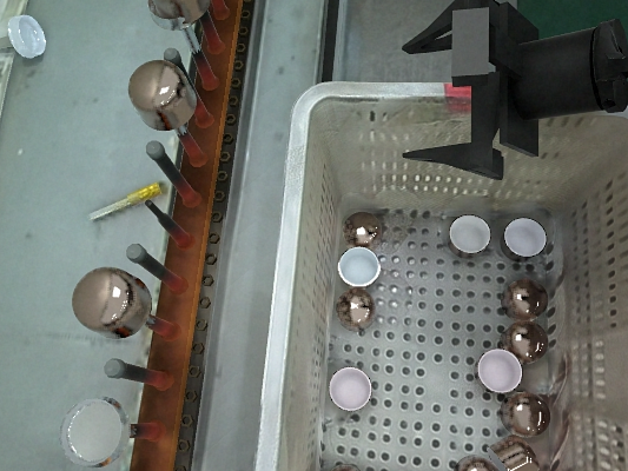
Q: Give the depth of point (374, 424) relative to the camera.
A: 30.8 in
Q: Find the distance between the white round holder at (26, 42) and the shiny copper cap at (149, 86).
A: 14.9 in
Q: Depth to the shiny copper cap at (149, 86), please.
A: 20.4 in
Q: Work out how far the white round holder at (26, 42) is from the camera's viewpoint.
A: 30.8 in
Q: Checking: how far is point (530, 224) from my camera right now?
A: 32.2 in
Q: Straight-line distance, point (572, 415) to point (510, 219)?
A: 10.9 in
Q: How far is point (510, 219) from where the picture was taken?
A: 33.4 in
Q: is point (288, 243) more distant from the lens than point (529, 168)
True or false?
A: false
